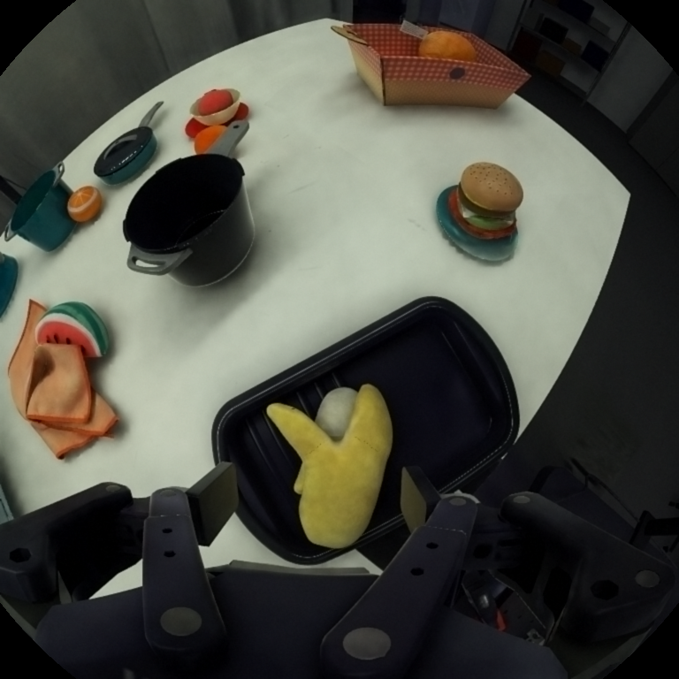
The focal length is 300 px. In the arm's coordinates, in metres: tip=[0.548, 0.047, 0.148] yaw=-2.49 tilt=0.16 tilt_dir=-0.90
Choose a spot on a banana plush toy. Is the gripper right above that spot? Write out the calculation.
Banana plush toy: pixel (354, 426)
Spot straight below the gripper: (325, 461)
Offset right in the picture ≈ 0.018 m
Offset up in the picture ≈ 0.022 m
Picture right, in the arm's axes = (cos(yaw), sin(yaw)) = (cos(-2.49), sin(-2.49)) = (-0.795, -0.606)
Picture up, in the arm's axes = (-sin(yaw), cos(yaw)) = (0.606, -0.795)
Move = offset right * picture right + offset up * picture up = 0.018 * (-0.795, -0.606) + 0.022 * (0.606, -0.795) = (-0.001, -0.028) m
New position = tip + move = (0.548, 0.047) + (-0.001, -0.028) = (0.547, 0.019) m
Length of the move = sqrt((-0.001)^2 + (-0.028)^2) = 0.028 m
Lined up (within 0.02 m)? 0.028 >= 0.02, so no
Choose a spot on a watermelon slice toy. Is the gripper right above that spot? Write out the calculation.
Watermelon slice toy: pixel (64, 316)
Spot straight below the gripper: (325, 461)
Offset right in the picture ≈ -0.285 m
Offset up in the picture ≈ 0.109 m
Picture right, in the arm's axes = (cos(yaw), sin(yaw)) = (cos(-2.49), sin(-2.49)) = (-0.795, -0.606)
Picture up, in the arm's axes = (-sin(yaw), cos(yaw)) = (0.606, -0.795)
Move = offset right * picture right + offset up * picture up = -0.285 * (-0.795, -0.606) + 0.109 * (0.606, -0.795) = (0.293, 0.086) m
New position = tip + move = (0.548, 0.047) + (0.293, 0.086) = (0.841, 0.133) m
Length of the move = sqrt(0.293^2 + 0.086^2) = 0.305 m
Lined up (within 0.02 m)? 0.305 >= 0.02, so no
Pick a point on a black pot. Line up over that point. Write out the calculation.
Black pot: pixel (191, 226)
Spot straight below the gripper: (325, 461)
Offset right in the picture ≈ -0.161 m
Offset up in the picture ≈ 0.227 m
Picture right, in the arm's axes = (cos(yaw), sin(yaw)) = (cos(-2.49), sin(-2.49)) = (-0.795, -0.606)
Picture up, in the arm's axes = (-sin(yaw), cos(yaw)) = (0.606, -0.795)
Move = offset right * picture right + offset up * picture up = -0.161 * (-0.795, -0.606) + 0.227 * (0.606, -0.795) = (0.266, -0.083) m
New position = tip + move = (0.548, 0.047) + (0.266, -0.083) = (0.814, -0.036) m
Length of the move = sqrt(0.266^2 + (-0.083)^2) = 0.279 m
Already lined up (within 0.02 m)? 0.279 >= 0.02, so no
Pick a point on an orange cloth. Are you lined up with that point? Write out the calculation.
Orange cloth: pixel (54, 390)
Spot straight below the gripper: (325, 461)
Offset right in the picture ≈ -0.309 m
Offset up in the picture ≈ 0.029 m
Picture right, in the arm's axes = (cos(yaw), sin(yaw)) = (cos(-2.49), sin(-2.49)) = (-0.795, -0.606)
Picture up, in the arm's axes = (-sin(yaw), cos(yaw)) = (0.606, -0.795)
Move = offset right * picture right + offset up * picture up = -0.309 * (-0.795, -0.606) + 0.029 * (0.606, -0.795) = (0.263, 0.164) m
New position = tip + move = (0.548, 0.047) + (0.263, 0.164) = (0.811, 0.211) m
Length of the move = sqrt(0.263^2 + 0.164^2) = 0.310 m
Lined up (within 0.02 m)? 0.310 >= 0.02, so no
